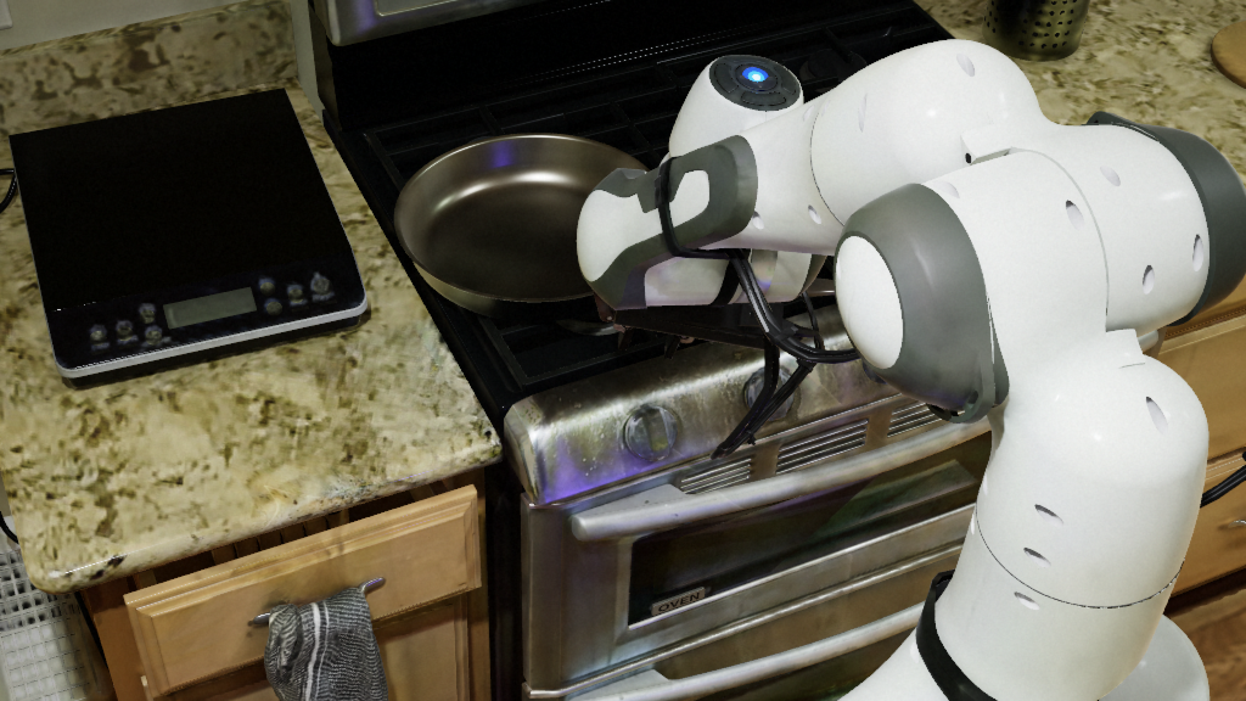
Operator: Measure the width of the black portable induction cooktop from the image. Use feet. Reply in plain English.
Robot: The width of the black portable induction cooktop is 1 foot.
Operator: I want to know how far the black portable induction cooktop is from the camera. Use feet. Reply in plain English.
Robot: The black portable induction cooktop lies at roughly 5 feet from the camera.
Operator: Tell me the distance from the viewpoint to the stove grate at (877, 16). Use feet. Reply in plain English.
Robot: The distance from the camera to the stove grate at (877, 16) is 7 feet.
